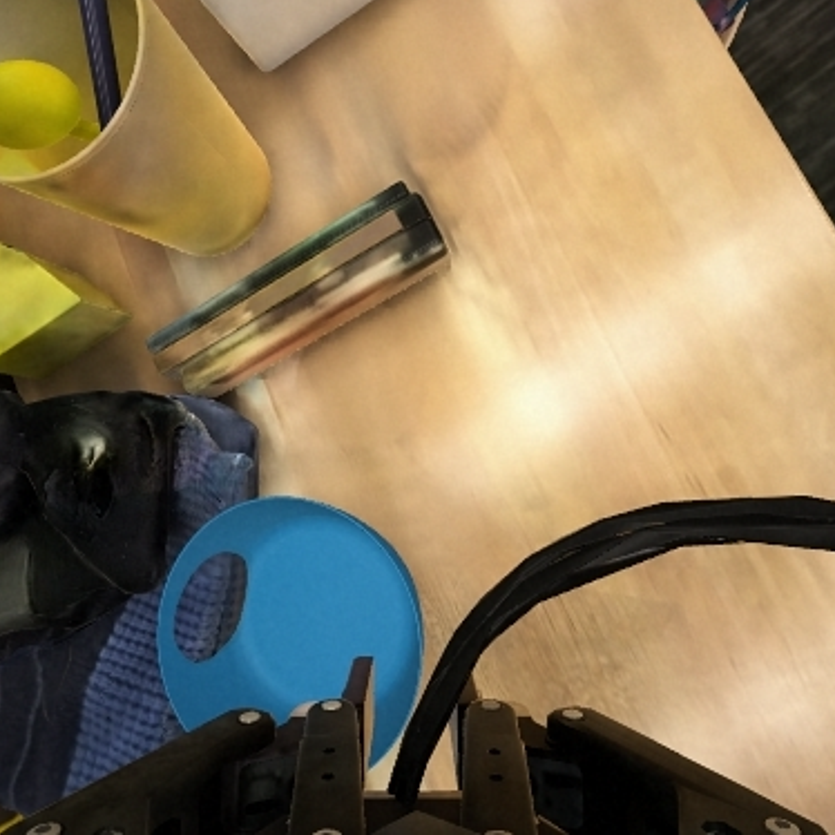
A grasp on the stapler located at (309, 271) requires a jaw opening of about 4.3 centimetres.
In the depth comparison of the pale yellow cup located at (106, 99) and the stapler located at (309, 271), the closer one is the pale yellow cup.
